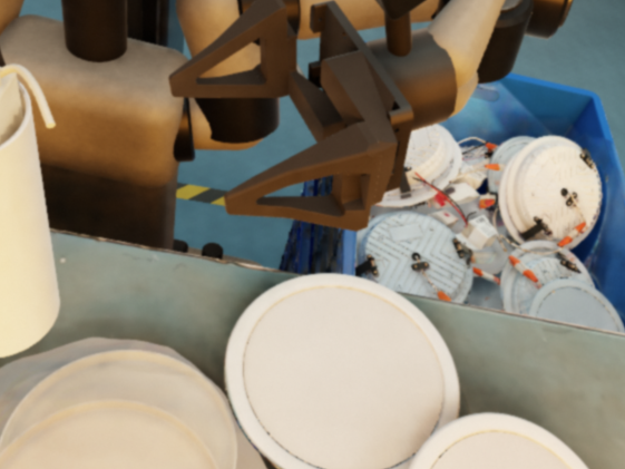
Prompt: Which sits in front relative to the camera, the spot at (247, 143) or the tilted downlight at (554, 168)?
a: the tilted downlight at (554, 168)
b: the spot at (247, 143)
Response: b

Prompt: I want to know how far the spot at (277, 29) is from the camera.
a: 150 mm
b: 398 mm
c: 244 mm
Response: b

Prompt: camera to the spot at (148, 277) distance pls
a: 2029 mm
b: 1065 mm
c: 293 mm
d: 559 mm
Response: d

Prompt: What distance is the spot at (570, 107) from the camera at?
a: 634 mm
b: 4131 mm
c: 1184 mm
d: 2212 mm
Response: c

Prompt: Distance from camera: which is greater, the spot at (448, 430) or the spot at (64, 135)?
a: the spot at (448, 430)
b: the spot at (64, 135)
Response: b

